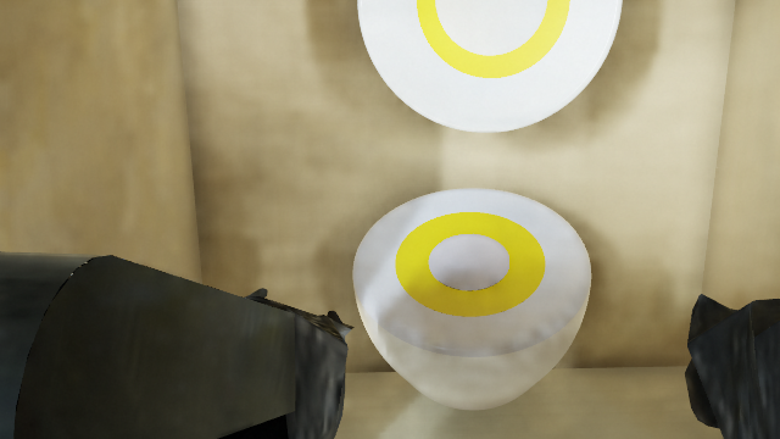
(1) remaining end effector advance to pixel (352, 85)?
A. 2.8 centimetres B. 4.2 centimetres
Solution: B
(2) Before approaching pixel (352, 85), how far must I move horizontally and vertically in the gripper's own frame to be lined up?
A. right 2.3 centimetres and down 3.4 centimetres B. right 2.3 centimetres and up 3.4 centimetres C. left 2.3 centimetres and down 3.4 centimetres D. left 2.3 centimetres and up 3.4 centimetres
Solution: D
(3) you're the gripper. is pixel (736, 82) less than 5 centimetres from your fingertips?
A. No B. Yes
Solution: A
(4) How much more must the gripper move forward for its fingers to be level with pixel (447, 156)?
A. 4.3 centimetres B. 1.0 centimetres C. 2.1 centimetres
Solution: A
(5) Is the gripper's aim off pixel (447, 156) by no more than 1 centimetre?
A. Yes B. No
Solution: B
